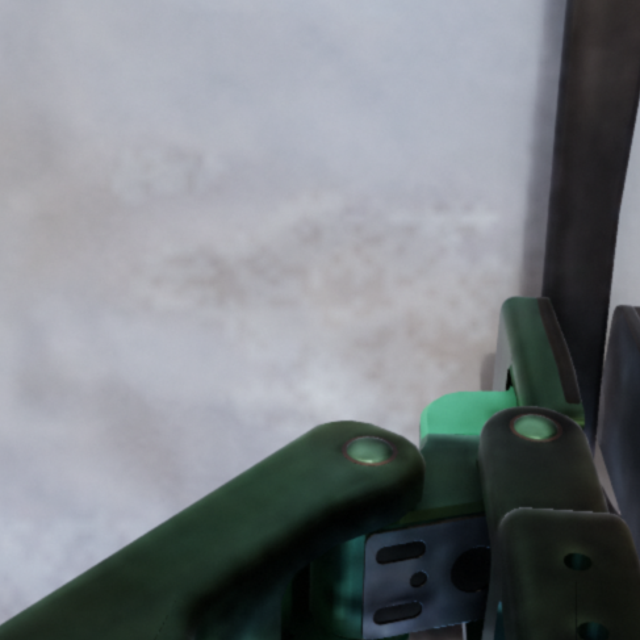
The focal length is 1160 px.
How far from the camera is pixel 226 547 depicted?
0.104 metres

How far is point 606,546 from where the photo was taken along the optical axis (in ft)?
0.322

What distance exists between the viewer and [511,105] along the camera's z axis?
0.632 feet

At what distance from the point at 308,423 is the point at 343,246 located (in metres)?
0.032

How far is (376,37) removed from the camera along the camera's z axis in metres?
0.194

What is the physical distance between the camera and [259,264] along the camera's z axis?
20.5 cm

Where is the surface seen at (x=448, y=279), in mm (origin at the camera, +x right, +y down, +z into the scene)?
(22, -7, 201)

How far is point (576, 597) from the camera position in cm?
9.2

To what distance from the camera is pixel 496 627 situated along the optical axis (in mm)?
103

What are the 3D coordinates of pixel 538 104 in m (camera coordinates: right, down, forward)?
(0.036, -0.035, 0.192)

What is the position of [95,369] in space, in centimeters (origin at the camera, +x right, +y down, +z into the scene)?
(-4.0, 0.9, 20.9)

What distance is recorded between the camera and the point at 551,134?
193 mm

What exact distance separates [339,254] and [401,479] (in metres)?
0.092

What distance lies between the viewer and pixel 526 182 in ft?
0.641
